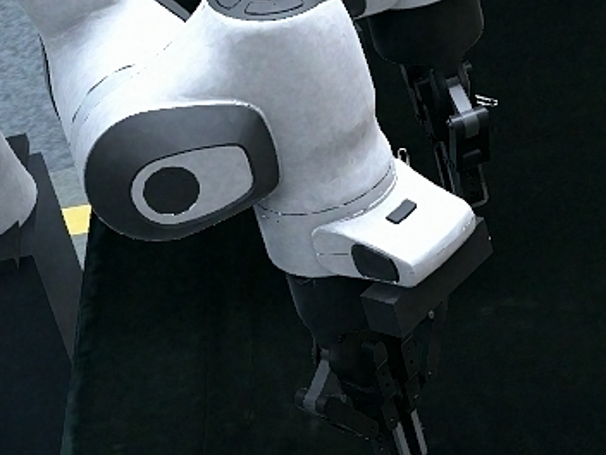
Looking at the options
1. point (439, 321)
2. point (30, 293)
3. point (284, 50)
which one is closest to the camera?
point (284, 50)

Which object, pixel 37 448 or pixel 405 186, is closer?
pixel 405 186

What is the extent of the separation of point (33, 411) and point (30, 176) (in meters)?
0.176

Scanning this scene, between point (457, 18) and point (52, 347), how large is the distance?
0.474 meters

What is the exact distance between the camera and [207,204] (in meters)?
1.970

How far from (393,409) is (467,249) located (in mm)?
136

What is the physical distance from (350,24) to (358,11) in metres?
0.253

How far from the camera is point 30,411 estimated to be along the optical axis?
101.94 inches

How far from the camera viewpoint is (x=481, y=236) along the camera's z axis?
2.041 meters

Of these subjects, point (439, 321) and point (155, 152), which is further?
point (439, 321)

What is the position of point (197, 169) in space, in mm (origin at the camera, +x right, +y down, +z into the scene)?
(-60, -33, 1957)

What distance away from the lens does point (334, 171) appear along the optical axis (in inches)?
78.49

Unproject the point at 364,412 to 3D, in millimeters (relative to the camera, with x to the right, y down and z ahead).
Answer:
(38, 114, 2117)

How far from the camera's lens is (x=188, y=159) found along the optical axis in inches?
76.87

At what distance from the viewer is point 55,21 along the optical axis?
2.038 metres

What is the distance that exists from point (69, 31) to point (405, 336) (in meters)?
0.277

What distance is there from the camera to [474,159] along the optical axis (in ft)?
7.551

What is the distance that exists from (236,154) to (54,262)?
64.7 cm

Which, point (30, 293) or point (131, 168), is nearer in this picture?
point (131, 168)

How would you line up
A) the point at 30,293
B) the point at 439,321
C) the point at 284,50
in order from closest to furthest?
the point at 284,50, the point at 439,321, the point at 30,293

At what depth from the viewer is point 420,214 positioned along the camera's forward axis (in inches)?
79.05

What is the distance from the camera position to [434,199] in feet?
6.620

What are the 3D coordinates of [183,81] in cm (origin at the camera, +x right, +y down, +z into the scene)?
(-6.8, -8.3, 195.7)
